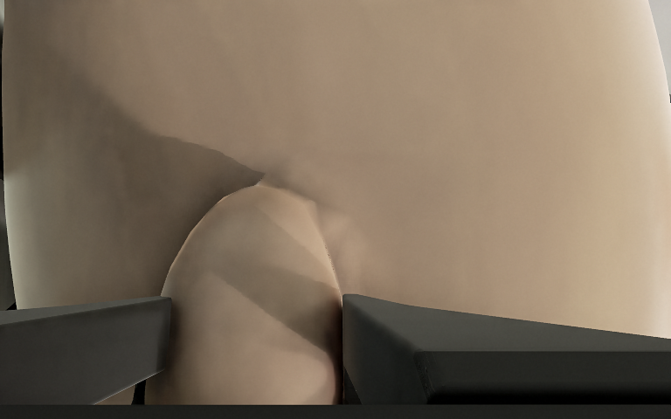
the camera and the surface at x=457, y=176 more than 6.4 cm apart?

yes

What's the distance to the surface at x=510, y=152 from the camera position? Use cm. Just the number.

12.5

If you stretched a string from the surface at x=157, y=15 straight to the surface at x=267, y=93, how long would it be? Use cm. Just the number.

2.5

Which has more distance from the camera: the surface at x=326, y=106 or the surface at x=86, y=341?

surface at x=326, y=106

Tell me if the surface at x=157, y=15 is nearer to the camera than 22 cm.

yes

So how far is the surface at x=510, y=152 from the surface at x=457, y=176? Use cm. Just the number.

1.2

